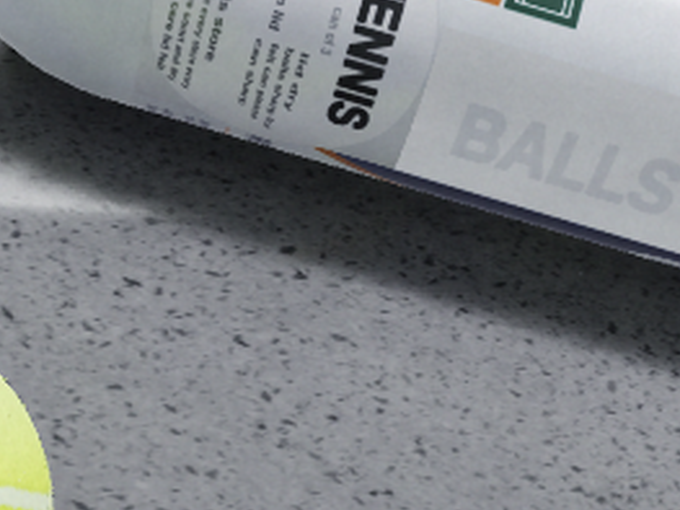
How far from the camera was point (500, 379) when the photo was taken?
1.259 ft

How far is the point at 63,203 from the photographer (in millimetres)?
389

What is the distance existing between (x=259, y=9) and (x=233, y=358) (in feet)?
0.255

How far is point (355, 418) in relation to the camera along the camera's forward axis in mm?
362

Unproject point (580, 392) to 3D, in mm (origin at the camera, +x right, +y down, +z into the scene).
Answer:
(55, 31, 388)

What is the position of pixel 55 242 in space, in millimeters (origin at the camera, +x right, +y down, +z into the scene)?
(-64, -3, 379)

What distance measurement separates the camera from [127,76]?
392 millimetres

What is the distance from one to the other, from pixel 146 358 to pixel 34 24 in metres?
0.085

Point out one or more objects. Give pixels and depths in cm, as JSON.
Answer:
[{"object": "tennis ball can", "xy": [435, 94], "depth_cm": 38.2}]

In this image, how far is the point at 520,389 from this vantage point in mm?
383

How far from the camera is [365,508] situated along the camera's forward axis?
34.3 cm

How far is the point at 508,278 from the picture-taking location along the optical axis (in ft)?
1.352

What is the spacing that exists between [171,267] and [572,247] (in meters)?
0.107

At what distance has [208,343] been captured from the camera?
0.367m
